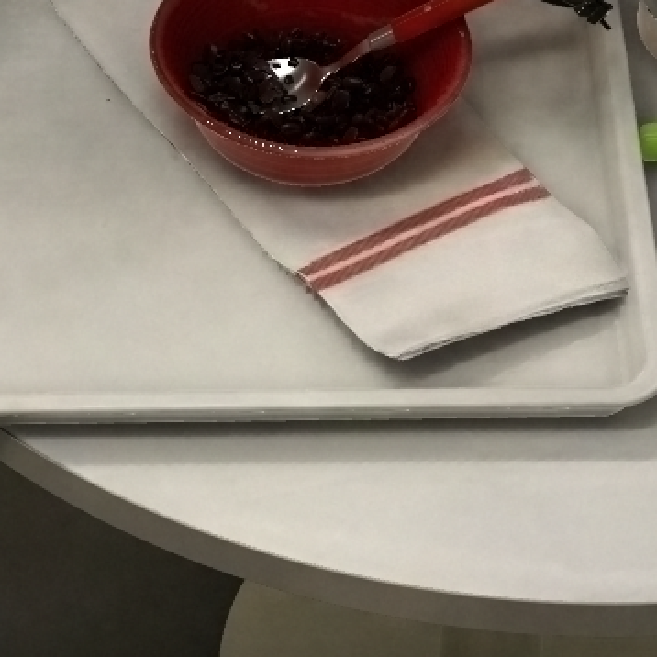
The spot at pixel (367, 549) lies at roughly 1.40 m from the camera.
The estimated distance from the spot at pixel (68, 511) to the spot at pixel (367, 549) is 0.95 m.
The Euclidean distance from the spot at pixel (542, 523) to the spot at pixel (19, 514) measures 0.97 m.
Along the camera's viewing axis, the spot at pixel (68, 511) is 2.32 m out.
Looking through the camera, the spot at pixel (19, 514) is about 2.32 m away.
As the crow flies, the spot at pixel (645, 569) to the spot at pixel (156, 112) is 0.38 m.
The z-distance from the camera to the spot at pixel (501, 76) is 1.60 m.
